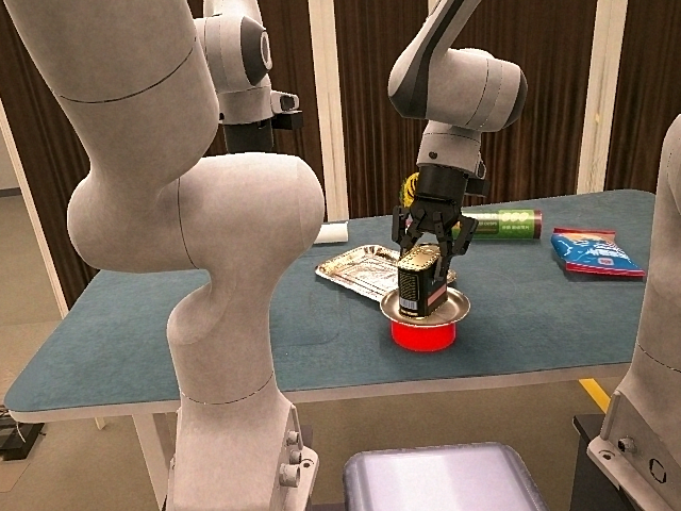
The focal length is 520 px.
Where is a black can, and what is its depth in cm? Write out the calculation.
Location: (413, 298)
Edge pixels: (420, 243), (423, 319)
Span in pixels = sqrt((423 - 420)^2 + (319 - 243)^2) = 76 px
Real span ≈ 12.7 cm
Distance = focal length * real span / span in pixels = 520 * 12.7 / 76 = 86.9 cm
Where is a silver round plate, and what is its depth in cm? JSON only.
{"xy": [460, 307], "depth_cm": 85.1}
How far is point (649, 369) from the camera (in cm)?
53.7
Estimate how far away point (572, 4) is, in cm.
140.2
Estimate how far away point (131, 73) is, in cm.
32.2
